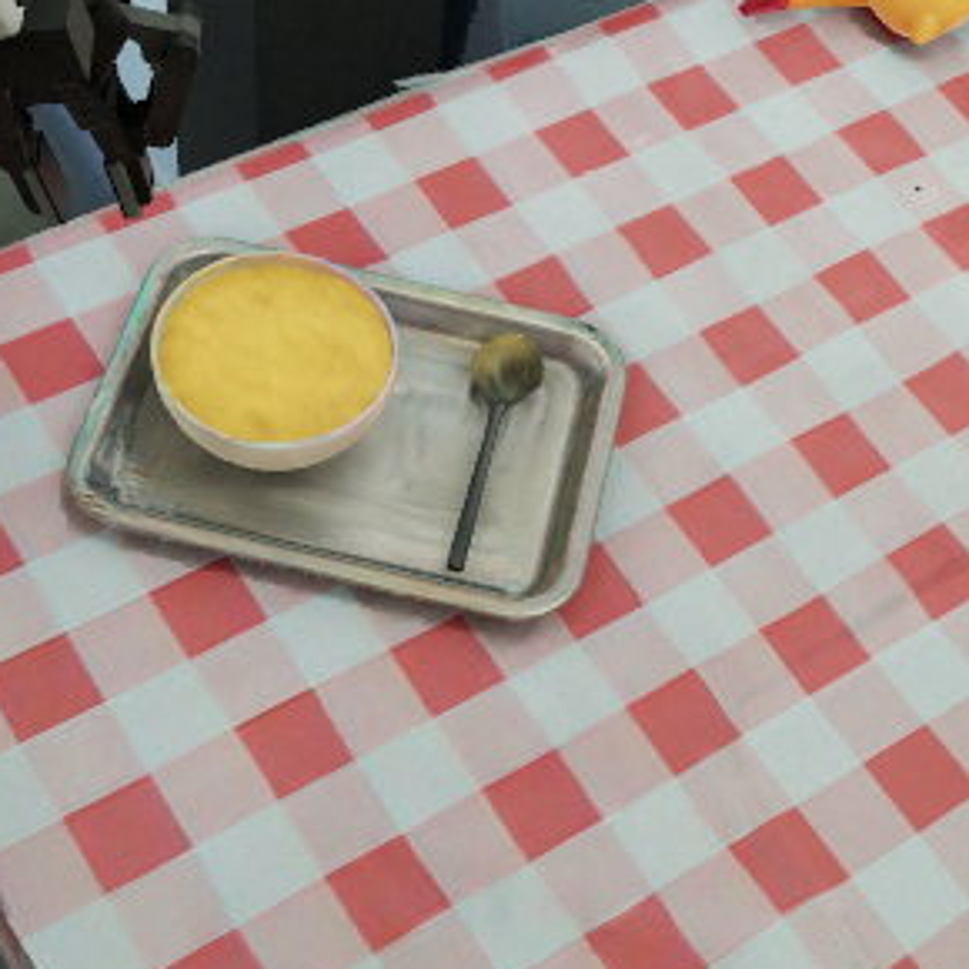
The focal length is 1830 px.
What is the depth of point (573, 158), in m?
1.039
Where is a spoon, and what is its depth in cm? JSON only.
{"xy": [499, 385], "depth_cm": 94.0}
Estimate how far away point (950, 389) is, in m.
0.987
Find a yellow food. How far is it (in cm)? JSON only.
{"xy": [242, 372], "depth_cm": 86.9}
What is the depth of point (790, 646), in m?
0.885
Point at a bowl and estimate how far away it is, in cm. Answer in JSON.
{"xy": [279, 452], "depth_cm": 84.3}
